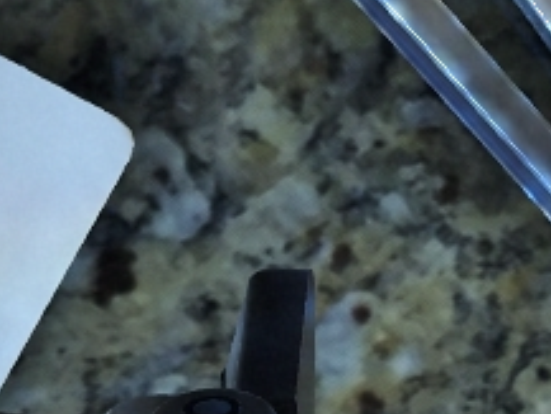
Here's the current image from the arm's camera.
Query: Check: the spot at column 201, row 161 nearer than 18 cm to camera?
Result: no
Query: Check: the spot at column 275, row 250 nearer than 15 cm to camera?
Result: no
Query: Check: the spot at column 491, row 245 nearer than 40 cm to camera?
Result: yes
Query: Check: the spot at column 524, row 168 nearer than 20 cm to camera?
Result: no
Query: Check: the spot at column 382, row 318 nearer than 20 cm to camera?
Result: no
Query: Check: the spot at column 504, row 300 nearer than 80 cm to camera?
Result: yes
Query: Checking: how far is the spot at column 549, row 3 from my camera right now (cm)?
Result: 31.2 cm
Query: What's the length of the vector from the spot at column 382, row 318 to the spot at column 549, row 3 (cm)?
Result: 6.9 cm
